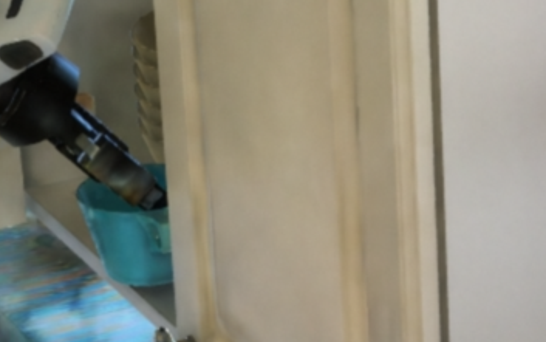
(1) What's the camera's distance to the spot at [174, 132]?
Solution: I'd estimate 1.83 m.
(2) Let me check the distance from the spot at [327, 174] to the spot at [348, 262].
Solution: Around 0.05 m.
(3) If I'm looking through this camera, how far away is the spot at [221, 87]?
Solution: About 1.73 m.
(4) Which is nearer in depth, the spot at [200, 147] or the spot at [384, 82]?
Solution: Going with the spot at [384, 82].
